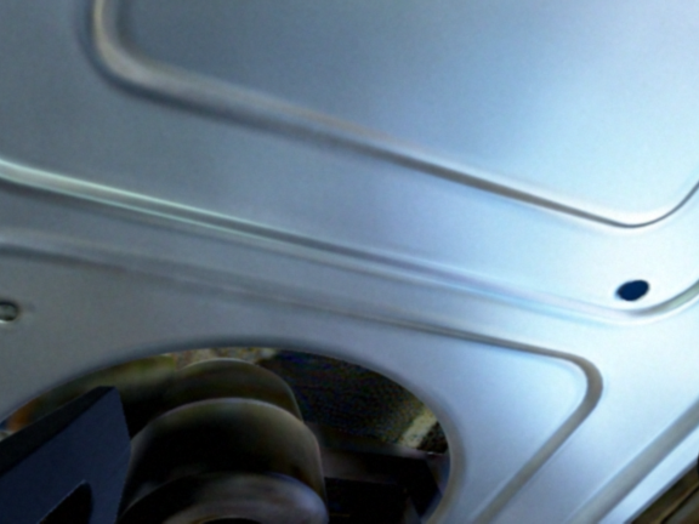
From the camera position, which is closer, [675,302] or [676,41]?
[676,41]

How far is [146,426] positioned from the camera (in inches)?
9.90

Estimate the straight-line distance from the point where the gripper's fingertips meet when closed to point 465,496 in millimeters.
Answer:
168

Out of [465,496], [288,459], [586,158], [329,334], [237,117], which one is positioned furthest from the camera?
[465,496]

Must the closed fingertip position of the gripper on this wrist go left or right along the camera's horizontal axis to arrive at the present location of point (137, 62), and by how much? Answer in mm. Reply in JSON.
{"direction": "left", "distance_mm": 49}

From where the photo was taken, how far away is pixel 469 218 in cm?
18.4

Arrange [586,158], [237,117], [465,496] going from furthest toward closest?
[465,496], [586,158], [237,117]

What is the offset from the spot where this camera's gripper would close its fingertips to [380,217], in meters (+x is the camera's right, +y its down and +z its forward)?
(-0.002, -0.035, 0.062)

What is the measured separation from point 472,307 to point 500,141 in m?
0.052

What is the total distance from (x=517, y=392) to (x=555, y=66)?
0.369 ft

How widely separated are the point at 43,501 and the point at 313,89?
0.092 metres

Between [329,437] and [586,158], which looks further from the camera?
[329,437]

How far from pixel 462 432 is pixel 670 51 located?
0.134 m

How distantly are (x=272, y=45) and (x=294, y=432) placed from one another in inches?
5.60

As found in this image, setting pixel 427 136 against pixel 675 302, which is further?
pixel 675 302

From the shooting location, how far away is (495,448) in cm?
25.4

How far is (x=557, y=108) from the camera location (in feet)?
0.543

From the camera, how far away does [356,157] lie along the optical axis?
16.7cm

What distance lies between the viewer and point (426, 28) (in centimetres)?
14.8

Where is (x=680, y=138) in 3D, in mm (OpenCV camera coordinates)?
(78, -29, 177)

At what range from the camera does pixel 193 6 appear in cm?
13.8

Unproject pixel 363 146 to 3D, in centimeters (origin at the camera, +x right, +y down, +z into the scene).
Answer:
(0.3, -2.5, 16.4)

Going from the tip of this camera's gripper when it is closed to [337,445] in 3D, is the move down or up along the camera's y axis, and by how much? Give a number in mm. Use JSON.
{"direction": "down", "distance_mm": 44}

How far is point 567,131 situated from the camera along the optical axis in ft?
0.558

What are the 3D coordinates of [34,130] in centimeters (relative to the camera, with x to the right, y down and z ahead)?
(-6.2, -2.6, 15.0)

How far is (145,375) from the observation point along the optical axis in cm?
25.8
